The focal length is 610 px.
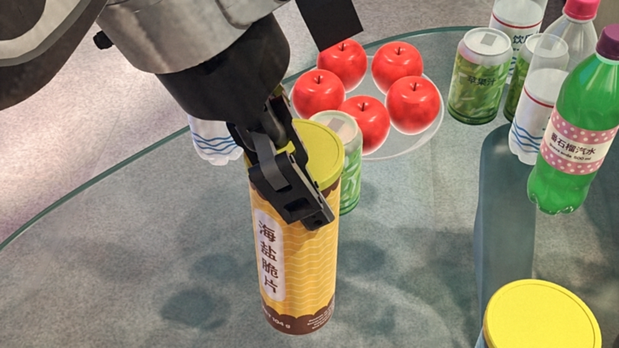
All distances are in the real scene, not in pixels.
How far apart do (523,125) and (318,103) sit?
0.243m

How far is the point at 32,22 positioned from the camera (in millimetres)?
209

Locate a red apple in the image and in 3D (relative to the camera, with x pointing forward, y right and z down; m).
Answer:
(409, 116), at (0.739, 0.122, -0.070)

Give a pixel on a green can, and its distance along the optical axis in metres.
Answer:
[486, 54], 0.715 metres

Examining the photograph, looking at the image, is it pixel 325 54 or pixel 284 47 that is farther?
pixel 325 54

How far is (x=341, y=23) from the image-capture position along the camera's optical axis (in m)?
0.304

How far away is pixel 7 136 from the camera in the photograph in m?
1.385

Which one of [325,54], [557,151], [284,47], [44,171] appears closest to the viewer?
[284,47]

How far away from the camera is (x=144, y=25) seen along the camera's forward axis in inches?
11.09

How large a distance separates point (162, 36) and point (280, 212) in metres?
0.129

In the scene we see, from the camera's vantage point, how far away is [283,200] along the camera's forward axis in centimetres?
35.8

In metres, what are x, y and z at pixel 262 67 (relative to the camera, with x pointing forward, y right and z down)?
(0.329, -0.025, -0.057)

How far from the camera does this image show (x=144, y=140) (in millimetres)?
1358

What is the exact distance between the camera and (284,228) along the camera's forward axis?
43.6 cm

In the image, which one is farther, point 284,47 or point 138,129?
point 138,129

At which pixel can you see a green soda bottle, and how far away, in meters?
(583,154), 0.608 meters

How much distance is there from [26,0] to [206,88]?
0.411ft

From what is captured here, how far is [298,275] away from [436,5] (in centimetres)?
136.6

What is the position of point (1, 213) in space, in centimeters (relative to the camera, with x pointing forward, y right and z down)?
(122.9, -62.3, 8.1)

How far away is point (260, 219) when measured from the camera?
44.4 centimetres
